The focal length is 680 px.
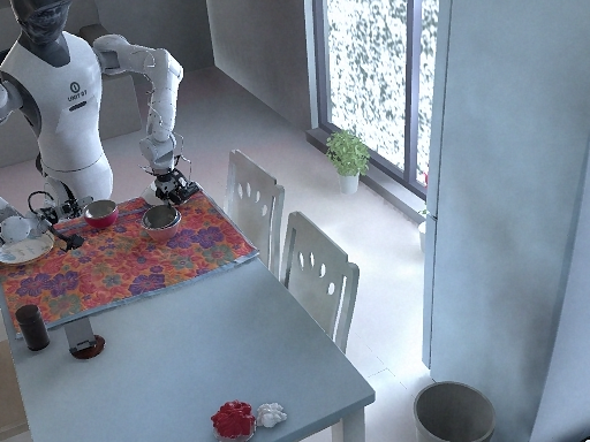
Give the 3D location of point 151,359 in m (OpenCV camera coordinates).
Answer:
(-0.399, 0.386, 1.895)

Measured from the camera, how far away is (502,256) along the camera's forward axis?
2.056 meters

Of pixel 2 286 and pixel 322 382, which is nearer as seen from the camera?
pixel 322 382

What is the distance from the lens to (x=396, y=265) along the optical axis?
11.142 feet

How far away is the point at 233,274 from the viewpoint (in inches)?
86.21

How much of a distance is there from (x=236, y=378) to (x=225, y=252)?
1.843ft

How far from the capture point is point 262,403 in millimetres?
1738

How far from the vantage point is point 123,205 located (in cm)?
258.4

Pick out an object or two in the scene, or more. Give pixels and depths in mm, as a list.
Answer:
- white decoration (266, 417): 1661 mm
- bowl (159, 218): 2411 mm
- phone stand (87, 343): 1892 mm
- chair (304, 238): 2151 mm
- dark flask (33, 333): 1913 mm
- red ornament (229, 427): 1609 mm

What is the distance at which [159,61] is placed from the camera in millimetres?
2289

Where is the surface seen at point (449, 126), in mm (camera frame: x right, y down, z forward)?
(477, -293, 2099)

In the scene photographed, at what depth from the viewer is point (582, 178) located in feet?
5.515

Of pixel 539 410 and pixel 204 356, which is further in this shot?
pixel 539 410

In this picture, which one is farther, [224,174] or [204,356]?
[224,174]

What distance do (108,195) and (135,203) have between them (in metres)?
0.158

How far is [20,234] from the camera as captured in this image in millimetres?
1955

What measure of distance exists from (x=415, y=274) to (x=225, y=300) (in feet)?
4.851

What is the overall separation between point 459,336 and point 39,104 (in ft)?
5.421
